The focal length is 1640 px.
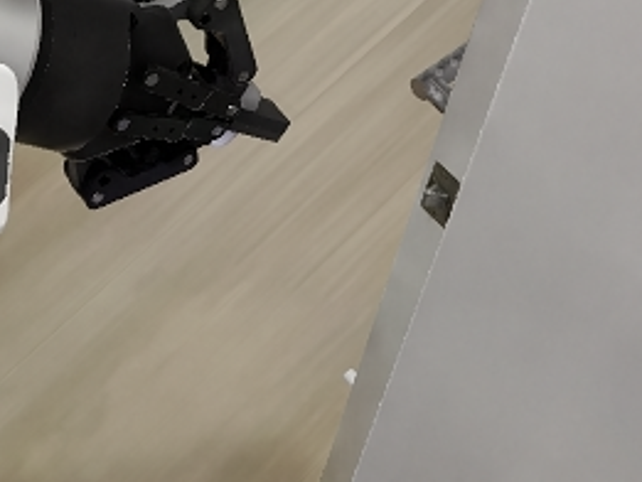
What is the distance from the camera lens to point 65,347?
205.6cm

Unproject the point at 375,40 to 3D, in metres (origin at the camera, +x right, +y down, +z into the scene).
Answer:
(0.078, -0.290, 2.388)

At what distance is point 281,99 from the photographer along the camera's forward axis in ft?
7.575

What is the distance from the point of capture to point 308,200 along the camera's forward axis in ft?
7.299

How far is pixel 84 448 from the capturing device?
78.21 inches

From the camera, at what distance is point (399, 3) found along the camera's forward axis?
2.432 m

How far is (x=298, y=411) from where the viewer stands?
2.053 m

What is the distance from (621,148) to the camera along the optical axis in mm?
618

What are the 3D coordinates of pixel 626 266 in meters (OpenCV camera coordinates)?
(0.122, 0.010, 0.661)

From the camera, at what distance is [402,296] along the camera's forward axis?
1235 millimetres

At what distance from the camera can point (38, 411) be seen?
2.004 meters

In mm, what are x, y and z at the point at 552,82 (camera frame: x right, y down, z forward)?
(87, -59, 620)
